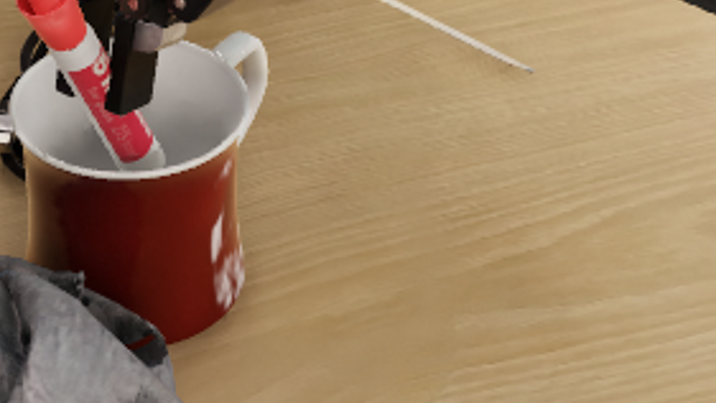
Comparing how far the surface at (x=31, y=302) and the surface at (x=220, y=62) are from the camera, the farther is the surface at (x=220, y=62).
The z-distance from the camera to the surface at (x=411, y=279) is 62.1 centimeters.
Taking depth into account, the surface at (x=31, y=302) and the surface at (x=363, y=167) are 22.0 centimeters apart.
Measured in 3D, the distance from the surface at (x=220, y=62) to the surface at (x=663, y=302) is 21.9 centimeters.
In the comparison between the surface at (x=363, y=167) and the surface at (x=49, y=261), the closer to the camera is the surface at (x=49, y=261).
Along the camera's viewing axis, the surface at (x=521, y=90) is 73.6 centimeters out.
